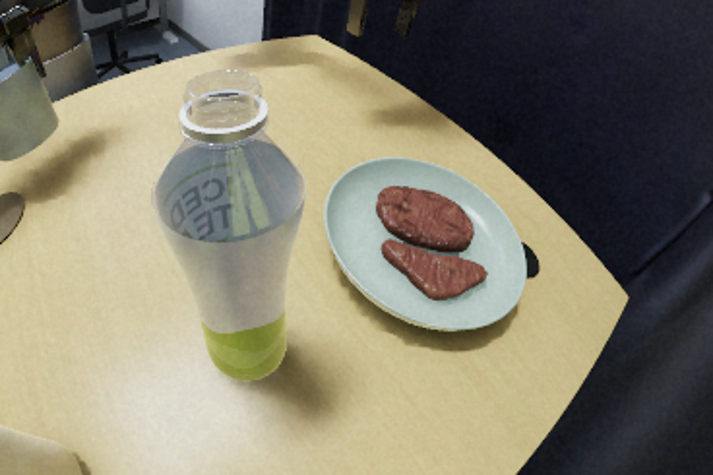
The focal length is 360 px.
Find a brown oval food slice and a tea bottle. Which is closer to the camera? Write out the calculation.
Brown oval food slice: at (411, 223), depth ≈ 35.2 cm
Tea bottle: at (233, 206), depth ≈ 11.6 cm
Comparison: 11.6 < 35.2
Closer: tea bottle
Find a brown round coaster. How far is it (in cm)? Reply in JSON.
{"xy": [6, 214], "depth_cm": 31.1}
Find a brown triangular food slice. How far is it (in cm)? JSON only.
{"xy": [444, 276], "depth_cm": 32.4}
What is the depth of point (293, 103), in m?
0.48
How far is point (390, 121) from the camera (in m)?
0.49
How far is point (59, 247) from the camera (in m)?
0.30
